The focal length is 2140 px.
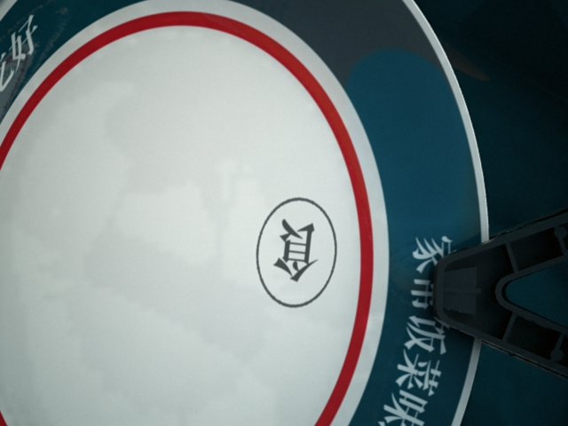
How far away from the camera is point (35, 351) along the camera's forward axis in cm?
47.4

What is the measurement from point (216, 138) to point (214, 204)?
1.6 centimetres

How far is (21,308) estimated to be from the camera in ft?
1.545

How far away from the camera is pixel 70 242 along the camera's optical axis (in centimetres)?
47.9

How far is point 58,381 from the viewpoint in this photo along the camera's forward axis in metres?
0.479

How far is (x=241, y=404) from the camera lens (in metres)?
0.517

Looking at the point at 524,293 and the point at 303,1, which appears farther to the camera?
the point at 524,293

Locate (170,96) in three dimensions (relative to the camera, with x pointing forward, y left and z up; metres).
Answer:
(0.497, 0.026, 0.027)

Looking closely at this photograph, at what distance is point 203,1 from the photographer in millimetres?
498

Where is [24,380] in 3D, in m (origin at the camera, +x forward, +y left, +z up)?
(0.472, 0.057, -0.037)

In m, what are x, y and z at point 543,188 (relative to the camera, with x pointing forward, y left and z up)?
(0.658, -0.080, 0.007)

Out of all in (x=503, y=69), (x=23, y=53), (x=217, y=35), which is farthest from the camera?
(x=503, y=69)

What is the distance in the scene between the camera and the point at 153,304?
0.497 metres

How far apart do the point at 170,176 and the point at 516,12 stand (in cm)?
14.3

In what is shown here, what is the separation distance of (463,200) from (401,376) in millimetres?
48

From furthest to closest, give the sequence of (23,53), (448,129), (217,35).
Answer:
(448,129) > (217,35) > (23,53)

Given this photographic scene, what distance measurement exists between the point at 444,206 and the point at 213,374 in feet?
0.256

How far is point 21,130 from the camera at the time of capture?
0.468 meters

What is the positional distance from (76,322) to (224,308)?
0.146 feet

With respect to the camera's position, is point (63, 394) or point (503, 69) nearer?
point (63, 394)

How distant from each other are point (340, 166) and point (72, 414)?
99 millimetres

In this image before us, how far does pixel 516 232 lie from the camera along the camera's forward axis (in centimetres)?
54.3
